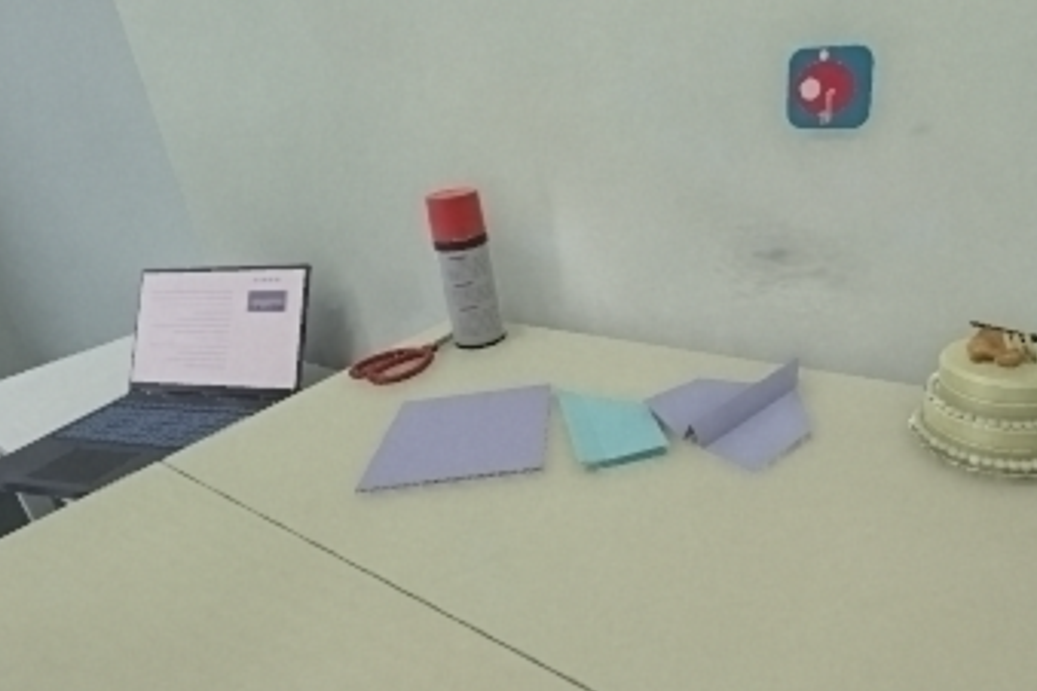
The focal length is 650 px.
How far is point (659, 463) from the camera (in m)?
0.499
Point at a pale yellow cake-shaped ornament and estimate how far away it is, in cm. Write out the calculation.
Pixel: (995, 383)
Edge pixels: (991, 473), (1020, 333)
Apparent size = √((1020 − 991)² + (473 − 333)²) = 143 px
Real size ≈ 9.7 cm
Depth = focal length × real size / apparent size = 650 × 9.7 / 143 = 44.1 cm
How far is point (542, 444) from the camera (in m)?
0.535
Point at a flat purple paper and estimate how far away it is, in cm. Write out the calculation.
Pixel: (475, 441)
Edge pixels: (379, 447), (547, 426)
Apparent size = √((547 − 379)² + (447 − 426)²) = 169 px
Real size ≈ 14.5 cm
Depth = focal length × real size / apparent size = 650 × 14.5 / 169 = 55.8 cm
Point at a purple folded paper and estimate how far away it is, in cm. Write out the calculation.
Pixel: (757, 414)
Edge pixels: (679, 435), (804, 409)
Apparent size = √((804 − 679)² + (435 − 409)²) = 128 px
Real size ≈ 10.6 cm
Depth = focal length × real size / apparent size = 650 × 10.6 / 128 = 53.8 cm
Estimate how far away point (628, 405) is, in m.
0.573
